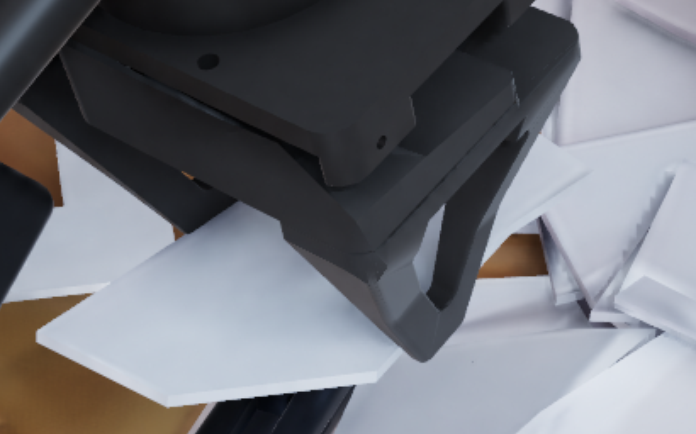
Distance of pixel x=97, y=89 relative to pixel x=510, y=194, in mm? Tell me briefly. Straight-line distance, pixel x=510, y=194 to pixel x=97, y=89: 122 millimetres.
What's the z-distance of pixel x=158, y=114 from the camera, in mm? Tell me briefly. The camera's distance to pixel x=158, y=114 comes out to 333 millimetres.
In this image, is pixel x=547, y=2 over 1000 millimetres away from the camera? No
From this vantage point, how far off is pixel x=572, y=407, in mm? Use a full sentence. Relative to the camera, pixel x=572, y=407 sits at a depth of 441 millimetres.
